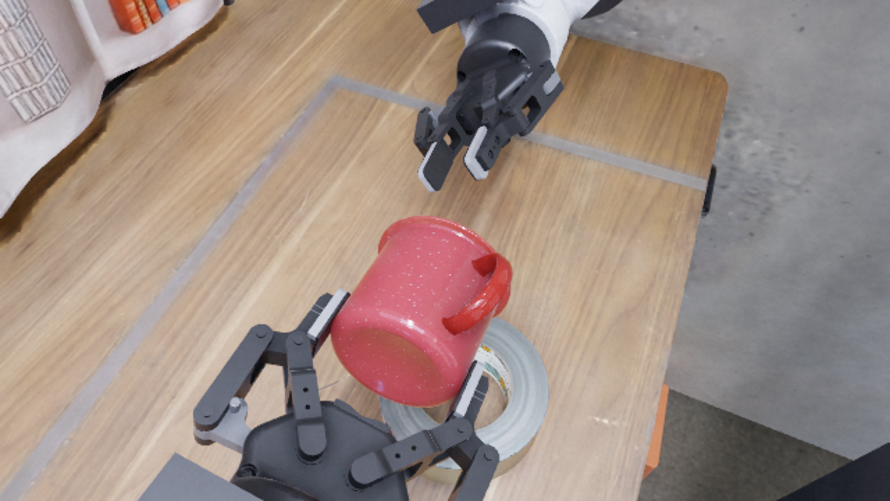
How much jaw opening does the red cup require?
(A) 1.6 inches
(B) 3.0 inches
(C) 10.4 inches
(D) 5.6 inches

(B) 3.0 inches

Length of the red cup?
(A) 2.4 inches
(B) 4.4 inches
(C) 1.3 inches
(D) 0.7 inches

(B) 4.4 inches

